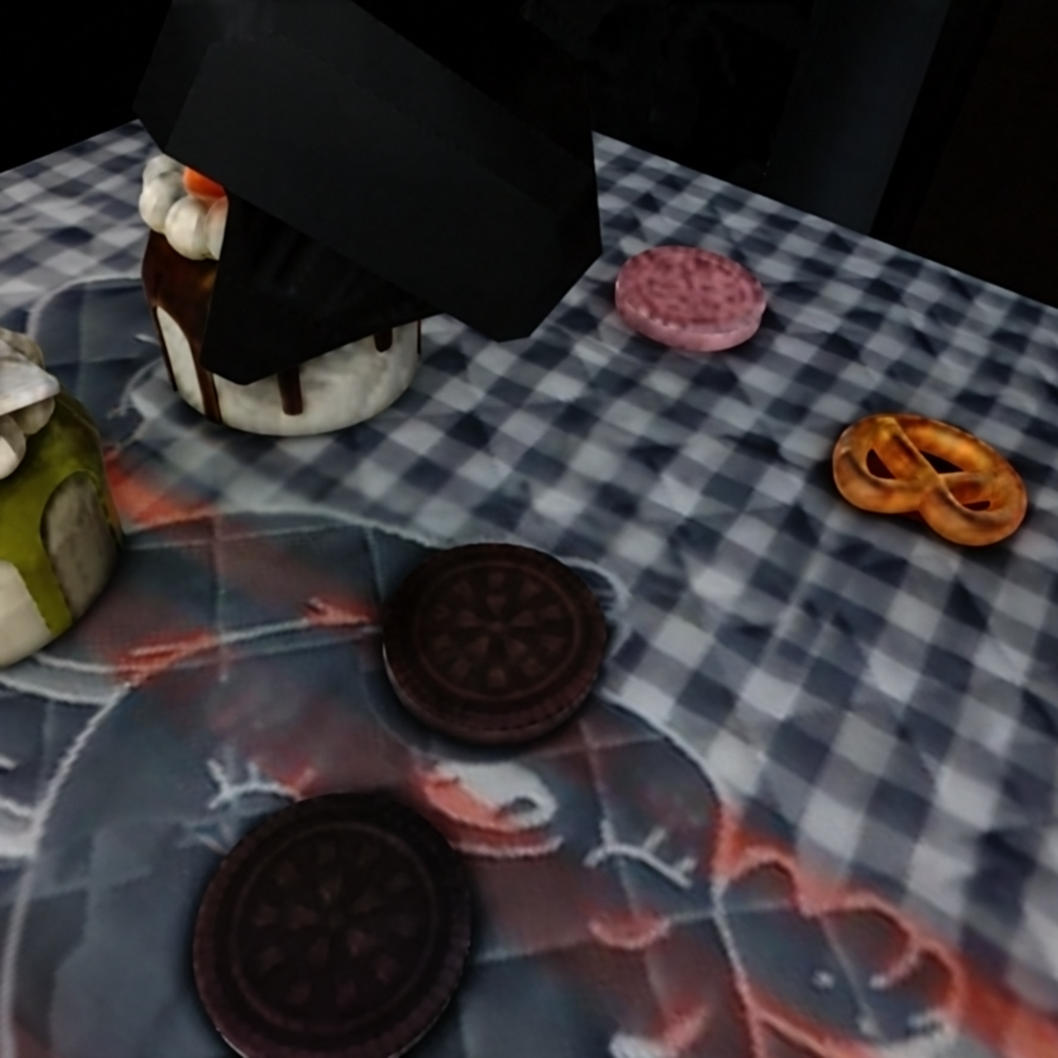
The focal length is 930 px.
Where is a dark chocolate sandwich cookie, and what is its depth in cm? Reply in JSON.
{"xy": [536, 636], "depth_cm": 19.2}
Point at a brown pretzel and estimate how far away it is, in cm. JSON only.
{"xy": [863, 478], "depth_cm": 22.8}
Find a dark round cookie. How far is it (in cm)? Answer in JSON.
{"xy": [333, 941], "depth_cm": 15.1}
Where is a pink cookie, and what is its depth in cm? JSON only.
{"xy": [719, 294], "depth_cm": 27.9}
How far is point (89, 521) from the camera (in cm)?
18.6
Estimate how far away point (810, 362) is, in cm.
27.2
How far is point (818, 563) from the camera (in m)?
0.22
